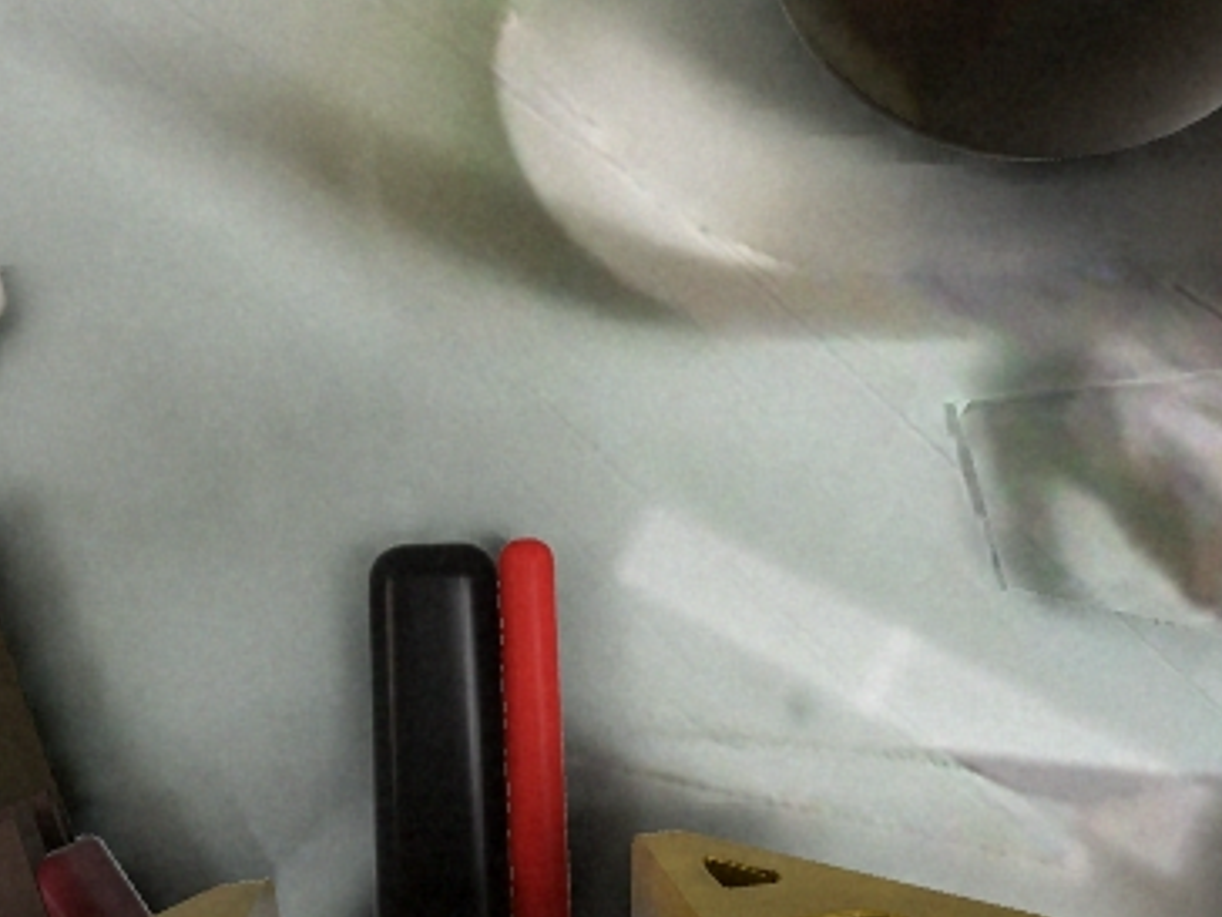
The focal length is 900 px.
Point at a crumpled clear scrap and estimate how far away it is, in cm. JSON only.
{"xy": [1196, 532], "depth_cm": 9.4}
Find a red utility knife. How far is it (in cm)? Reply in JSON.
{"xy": [31, 891], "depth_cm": 8.7}
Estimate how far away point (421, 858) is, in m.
0.089
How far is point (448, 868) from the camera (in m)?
0.089
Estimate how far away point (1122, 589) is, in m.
0.098
